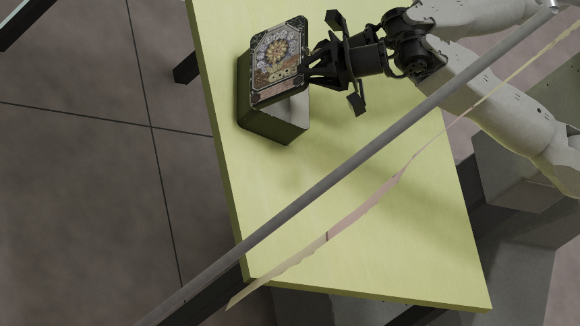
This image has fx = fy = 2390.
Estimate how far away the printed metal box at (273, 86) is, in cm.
457.4
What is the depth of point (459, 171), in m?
5.098
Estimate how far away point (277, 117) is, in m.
4.595
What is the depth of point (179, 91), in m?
5.556
